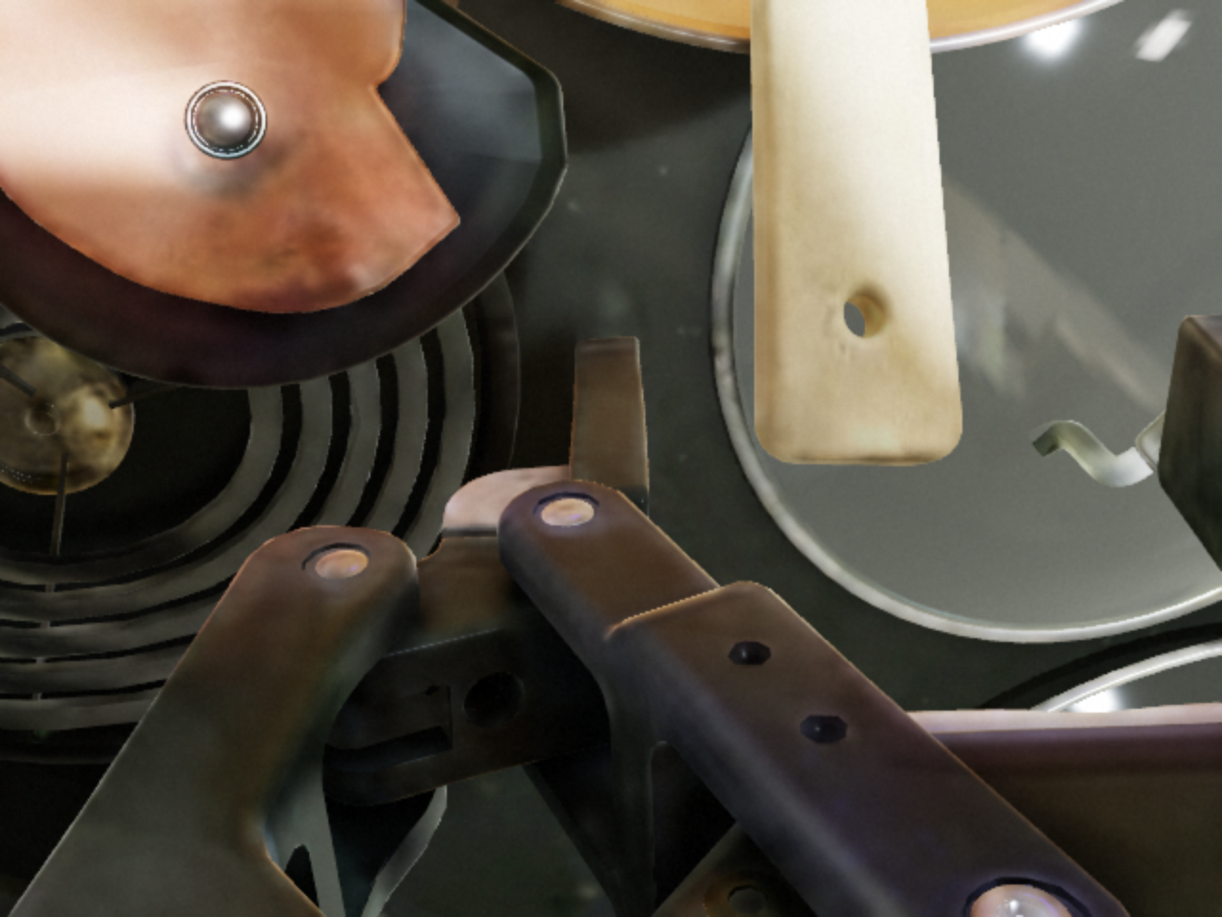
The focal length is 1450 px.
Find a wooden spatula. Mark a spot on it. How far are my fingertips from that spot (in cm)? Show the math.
Where the fingertips would meet: at (896, 386), depth ≈ 17.1 cm
Wooden spatula: at (810, 69), depth ≈ 18.9 cm
Ahead = object depth - fingertip depth = 18.9 - 17.1 = 1.8 cm
Right of the fingertips ≈ -0.8 cm
Down from the fingertips ≈ -4.2 cm
Straight-line distance = sqrt(ahead^2 + right^2 + down^2) = sqrt(1.8^2 + (-0.8)^2 + (-4.2)^2) = 4.6 cm
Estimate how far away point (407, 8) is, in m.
0.177
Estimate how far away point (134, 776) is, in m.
0.094
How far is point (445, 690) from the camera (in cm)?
12.0
